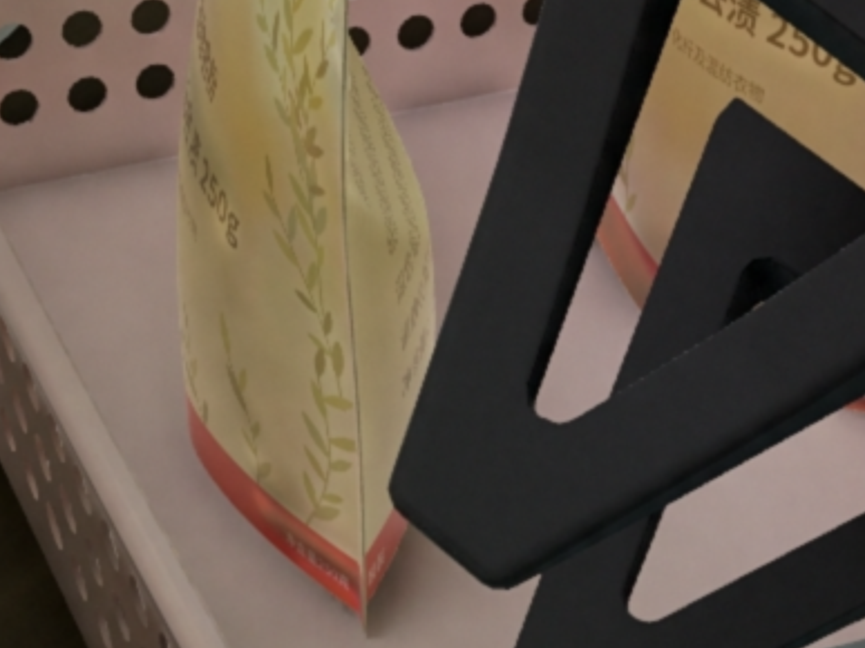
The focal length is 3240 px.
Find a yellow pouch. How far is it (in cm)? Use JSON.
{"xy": [354, 280], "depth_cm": 53.9}
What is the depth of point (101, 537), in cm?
52.9
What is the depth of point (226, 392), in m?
0.590
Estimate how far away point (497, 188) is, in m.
0.300
